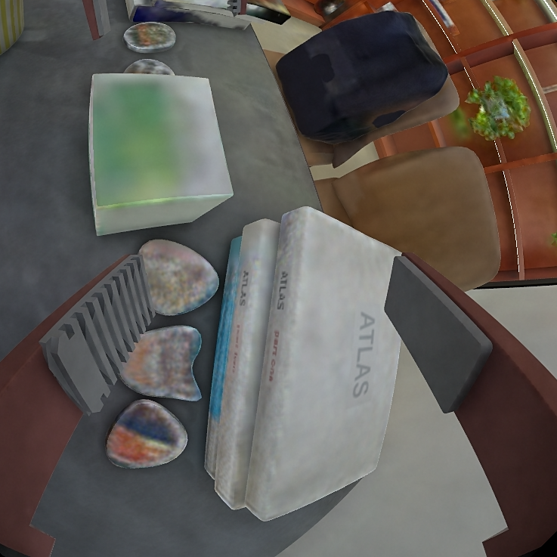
Input: Right or left: which way to slide the gripper toward the green white box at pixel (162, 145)?
Output: Left.
Input: What's the left-right and up-down distance between where the gripper is pointing and the spot at pixel (184, 401)? Report lengths in mm.
Output: 67 millimetres to the left / 140 millimetres down.
Input: Quick check: the small mottled disc @ (144, 34) or the multicolored rounded disc @ (160, 439), which is closer to the claw?
Output: The multicolored rounded disc.
Input: If the gripper were to line up with the spot at pixel (197, 198), would it shift left or right?
Output: Left.
Input: What's the distance between the gripper's fingertips and the spot at pixel (129, 23)? Report lengths in mm.
Output: Approximately 305 millimetres.
Input: How far must you still advance to be level with the green white box? Report lengths in mm.
Output: Approximately 74 millimetres.
